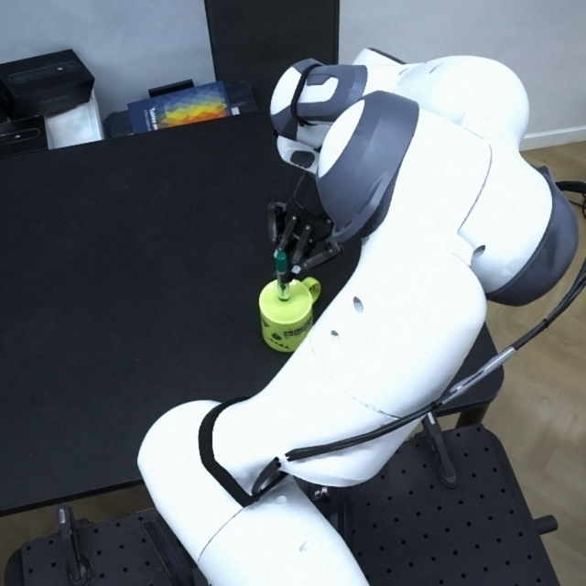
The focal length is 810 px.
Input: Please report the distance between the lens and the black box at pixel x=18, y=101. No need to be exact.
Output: I'd estimate 6 ft.
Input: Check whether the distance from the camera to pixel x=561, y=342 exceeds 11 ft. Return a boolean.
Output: False
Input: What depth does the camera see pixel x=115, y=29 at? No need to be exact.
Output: Around 6 ft.
